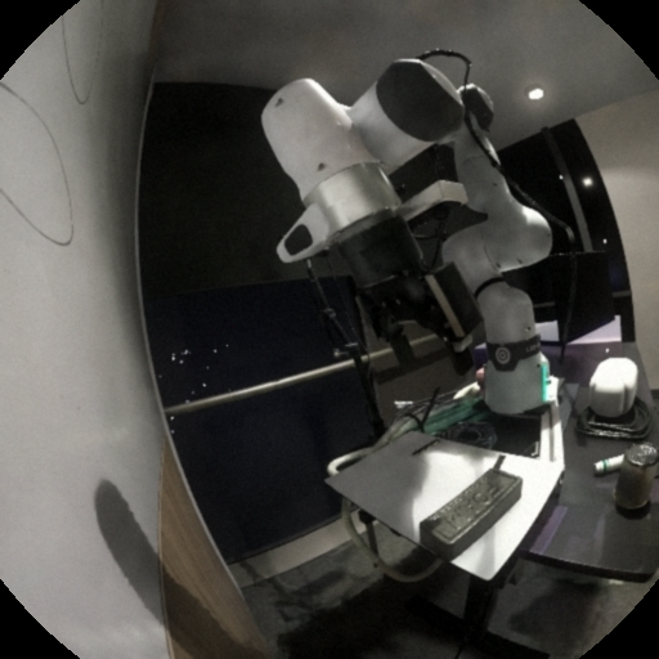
**Question:** Relative to the dark grey block at column 456, row 533, how far back does the white rounded block at column 613, row 382 sit? Answer in m.
**Answer:** 0.135

**Question:** Relative to the metal container at column 624, row 458, how far back does the black cable coil at column 621, row 436 sit? Answer in m.
**Answer:** 0.093

**Question:** Relative to the flat white board at column 438, row 478, how far back does point column 232, row 268 sit? Answer in m.
**Answer:** 0.759

**Question:** Can you measure the white rounded block at column 613, row 382 to point column 198, row 206? Answer in m.
**Answer:** 1.429

